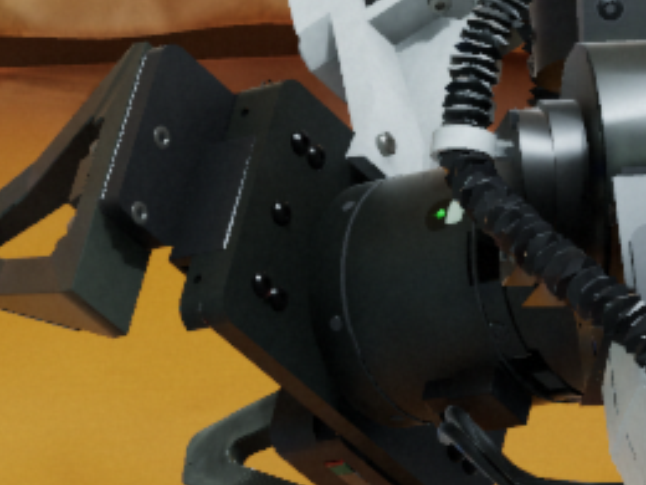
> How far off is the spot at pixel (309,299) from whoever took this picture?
roughly 0.885m
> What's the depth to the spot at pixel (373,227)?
roughly 0.879m
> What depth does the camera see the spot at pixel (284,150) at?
roughly 0.887m
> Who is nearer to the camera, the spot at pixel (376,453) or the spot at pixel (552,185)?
the spot at pixel (552,185)
